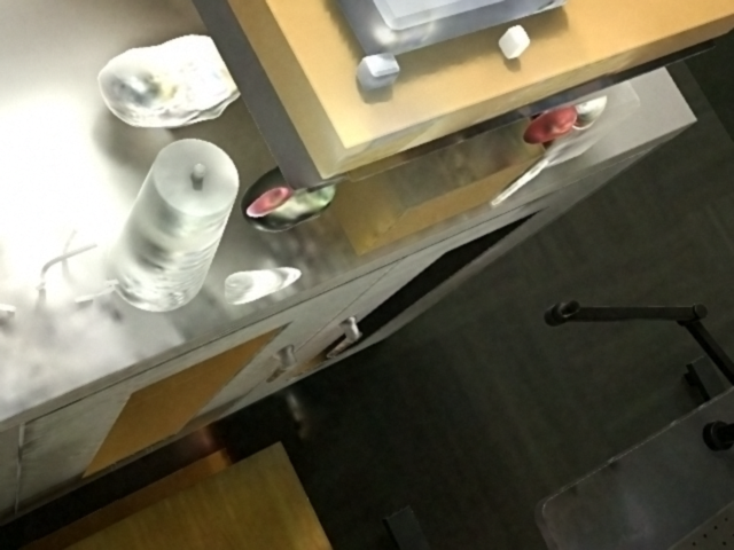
If I'm looking through this camera, how far away is the tapered cylinder seen at (186, 185)?
~615 mm
If I'm looking through this camera, how far away is the small white wedge seen at (264, 284)?
~743 mm
If I'm looking through this camera, how far away is the cabinet door seen at (168, 415)?
~1292 mm
If I'm looking through this camera, how far away is the white block seen at (509, 46)?
~637 mm
If I'm looking through this camera, how far away is the white bag seen at (178, 79)?
~776 mm
